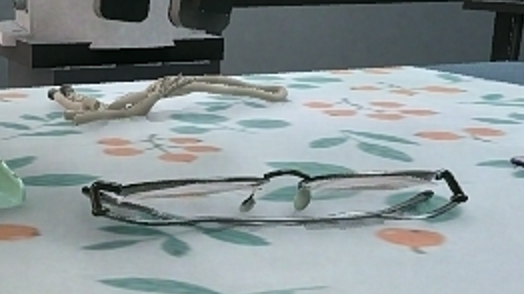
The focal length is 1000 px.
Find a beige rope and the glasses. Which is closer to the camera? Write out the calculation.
Beige rope: pixel (77, 107), depth: about 58.2 cm
Glasses: pixel (209, 193), depth: about 37.4 cm
Comparison: 37.4 < 58.2
Answer: glasses
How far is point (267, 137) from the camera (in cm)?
51.7
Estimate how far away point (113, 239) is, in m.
0.341
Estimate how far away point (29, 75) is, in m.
0.865
